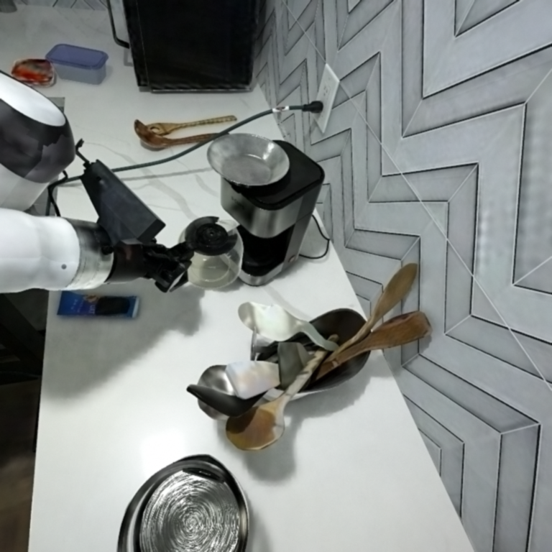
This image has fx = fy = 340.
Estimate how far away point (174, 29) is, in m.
0.974
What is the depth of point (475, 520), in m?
0.533
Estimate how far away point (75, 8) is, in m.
1.349
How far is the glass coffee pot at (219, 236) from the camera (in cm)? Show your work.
True size ≈ 13.4 cm
Opposite edges: (195, 219), (211, 289)
Apparent size = √((211 − 195)² + (289 − 219)²) = 72 px
Distance = focal length × true size ÷ apparent size = 340 × 13.4 ÷ 72 = 63.3 cm
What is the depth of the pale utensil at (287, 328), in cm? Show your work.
True size ≈ 4.5 cm
Opposite edges: (281, 341), (294, 316)
Apparent size = √((294 − 281)² + (341 − 316)²) = 28 px
Distance = focal length × true size ÷ apparent size = 340 × 4.5 ÷ 28 = 54.6 cm
